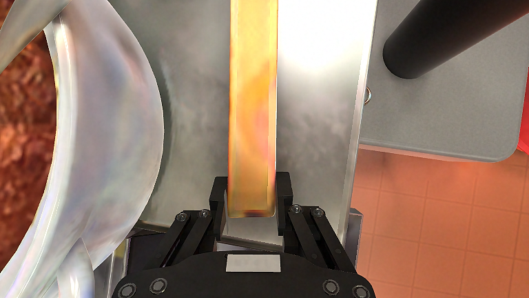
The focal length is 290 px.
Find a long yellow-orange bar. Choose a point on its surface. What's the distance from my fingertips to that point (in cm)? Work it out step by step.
Where the fingertips would meet: at (252, 184), depth ~ 16.4 cm
Long yellow-orange bar: at (248, 185), depth ~ 15.5 cm
Forward = object depth - fingertip depth = 15.5 - 16.4 = -0.9 cm
Right of the fingertips ~ -0.2 cm
Down from the fingertips ~ -0.1 cm
Total distance = sqrt(forward**2 + right**2 + down**2) = sqrt((-0.9)**2 + (-0.2)**2 + (-0.1)**2) = 0.9 cm
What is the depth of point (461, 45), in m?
0.50
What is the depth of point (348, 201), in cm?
18.9
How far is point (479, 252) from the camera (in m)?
0.94
